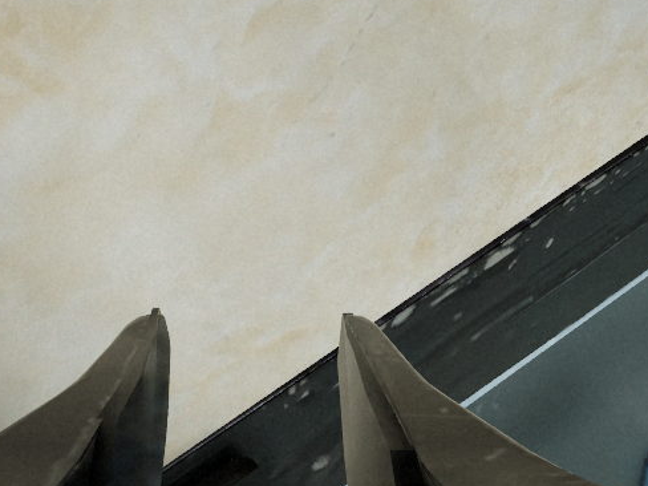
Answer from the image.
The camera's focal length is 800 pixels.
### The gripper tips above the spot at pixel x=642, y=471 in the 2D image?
yes

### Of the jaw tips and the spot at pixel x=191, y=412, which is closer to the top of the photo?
the jaw tips

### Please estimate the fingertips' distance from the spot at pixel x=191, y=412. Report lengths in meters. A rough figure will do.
approx. 0.23 m

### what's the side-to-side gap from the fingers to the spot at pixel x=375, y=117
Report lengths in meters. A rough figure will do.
right by 0.05 m

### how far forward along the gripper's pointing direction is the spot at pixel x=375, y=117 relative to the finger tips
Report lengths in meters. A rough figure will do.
approx. 0.15 m

